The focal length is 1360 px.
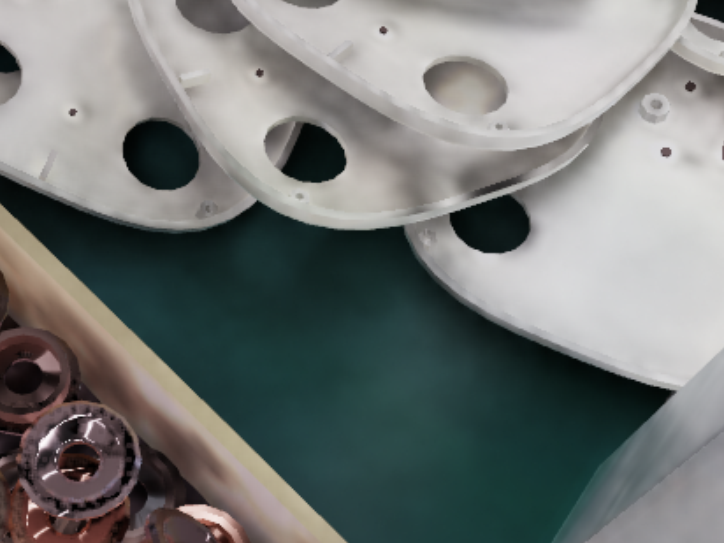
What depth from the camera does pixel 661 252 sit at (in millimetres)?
335

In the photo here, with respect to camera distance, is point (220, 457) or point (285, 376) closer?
point (220, 457)

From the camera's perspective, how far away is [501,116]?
1.012ft

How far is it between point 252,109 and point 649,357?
0.352ft

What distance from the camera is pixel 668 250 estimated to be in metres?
0.335

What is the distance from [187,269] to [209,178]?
24 mm

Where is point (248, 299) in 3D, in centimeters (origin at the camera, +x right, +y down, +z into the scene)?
(-2.7, 0.7, 32.8)

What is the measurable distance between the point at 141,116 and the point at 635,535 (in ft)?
0.522

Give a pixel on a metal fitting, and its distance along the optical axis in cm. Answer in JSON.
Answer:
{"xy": [60, 426], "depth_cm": 23.4}

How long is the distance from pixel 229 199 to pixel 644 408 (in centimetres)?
11.1

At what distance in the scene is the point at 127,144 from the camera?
1.115 feet

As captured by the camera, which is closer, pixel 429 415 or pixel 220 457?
pixel 220 457

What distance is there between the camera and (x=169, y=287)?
0.326 m

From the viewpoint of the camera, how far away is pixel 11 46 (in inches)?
12.82

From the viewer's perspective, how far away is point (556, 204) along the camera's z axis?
0.339 m

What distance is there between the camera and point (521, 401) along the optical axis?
32.8cm

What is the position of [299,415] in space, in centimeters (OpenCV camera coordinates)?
(-1.5, 3.3, 31.8)

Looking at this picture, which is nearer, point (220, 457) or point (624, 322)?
point (220, 457)
